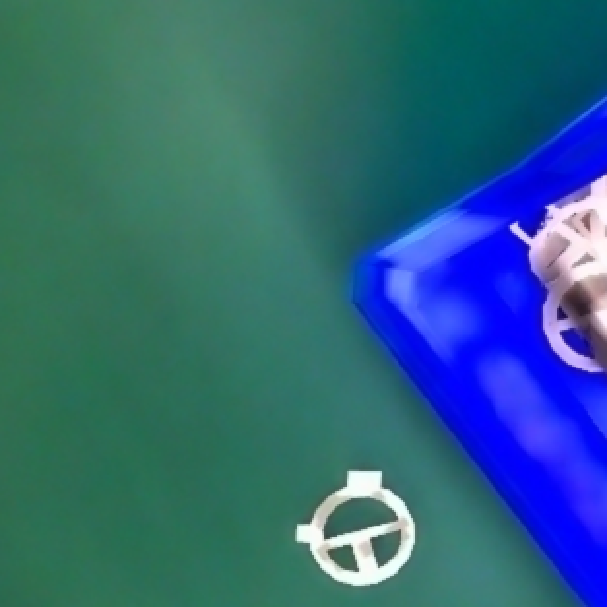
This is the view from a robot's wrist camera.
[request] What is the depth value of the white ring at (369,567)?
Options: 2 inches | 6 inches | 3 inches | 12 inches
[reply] 6 inches
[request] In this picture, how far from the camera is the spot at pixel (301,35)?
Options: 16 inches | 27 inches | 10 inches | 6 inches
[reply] 6 inches
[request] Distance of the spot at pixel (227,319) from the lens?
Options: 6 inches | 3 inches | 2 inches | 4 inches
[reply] 6 inches
